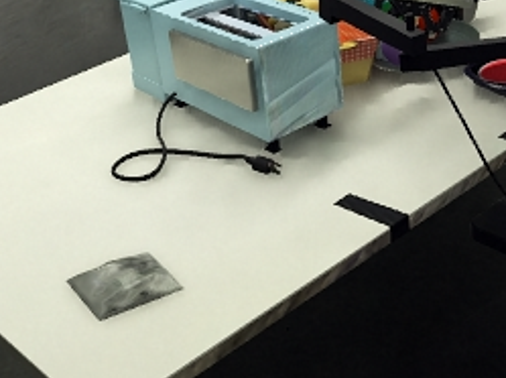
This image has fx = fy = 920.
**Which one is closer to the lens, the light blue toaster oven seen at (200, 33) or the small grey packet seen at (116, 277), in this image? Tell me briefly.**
Should be the small grey packet.

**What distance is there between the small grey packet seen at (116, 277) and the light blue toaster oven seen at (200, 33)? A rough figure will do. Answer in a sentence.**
It comes to 0.5m.

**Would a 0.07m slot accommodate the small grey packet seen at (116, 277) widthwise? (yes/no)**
no

